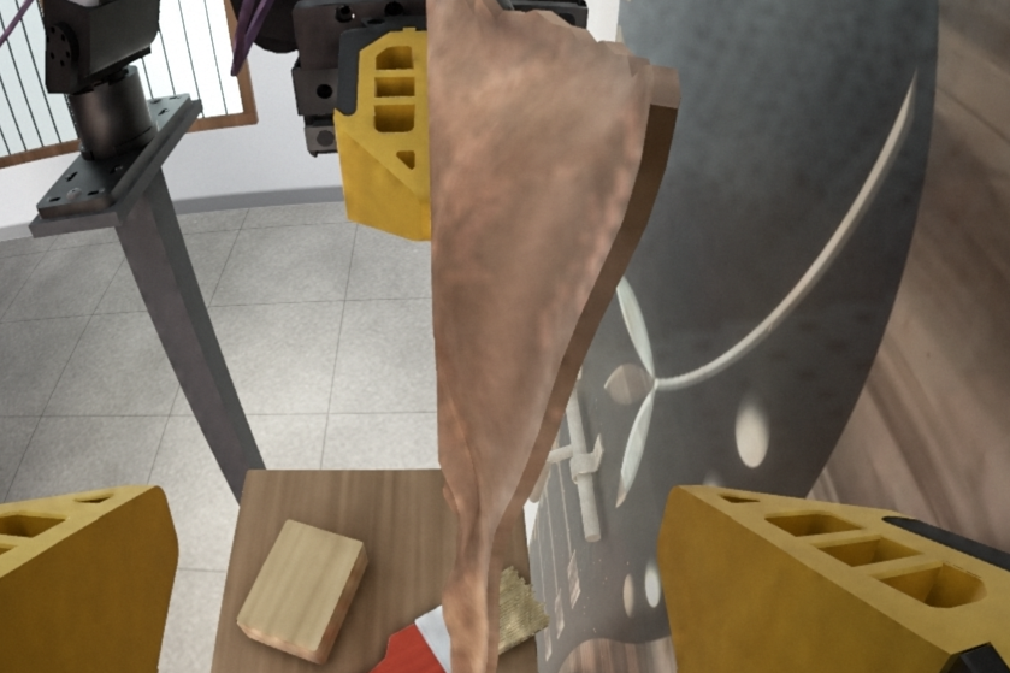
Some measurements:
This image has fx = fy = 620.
**Check whether the wooden sanding block at (301, 623) measures more than 0.045 m from side to side. True or false?**
True.

